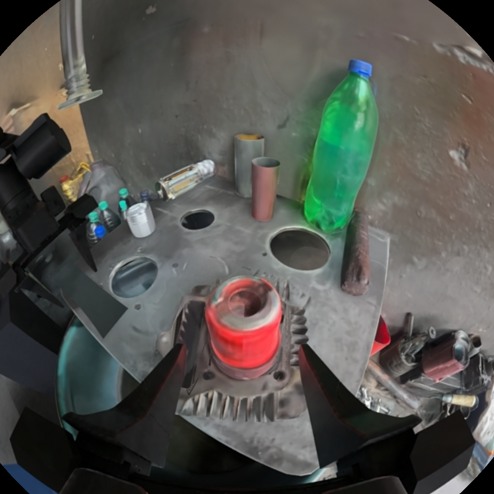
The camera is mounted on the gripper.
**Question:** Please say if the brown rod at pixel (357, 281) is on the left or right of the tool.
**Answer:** right

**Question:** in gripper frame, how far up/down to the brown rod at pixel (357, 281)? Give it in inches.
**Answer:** down by 1.4 in

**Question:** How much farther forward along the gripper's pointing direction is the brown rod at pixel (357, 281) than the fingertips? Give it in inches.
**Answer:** approx. 4.8 in

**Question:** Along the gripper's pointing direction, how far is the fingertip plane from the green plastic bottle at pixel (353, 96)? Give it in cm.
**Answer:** approx. 18.3 cm

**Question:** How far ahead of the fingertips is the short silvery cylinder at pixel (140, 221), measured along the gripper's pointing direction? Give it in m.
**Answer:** approx. 0.228 m

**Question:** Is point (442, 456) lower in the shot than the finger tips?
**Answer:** yes

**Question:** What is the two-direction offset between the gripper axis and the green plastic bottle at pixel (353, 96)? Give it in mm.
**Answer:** right by 136 mm, up by 192 mm

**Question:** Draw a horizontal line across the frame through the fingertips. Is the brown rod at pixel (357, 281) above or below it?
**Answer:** above

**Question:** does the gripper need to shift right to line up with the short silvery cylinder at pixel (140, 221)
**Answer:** no

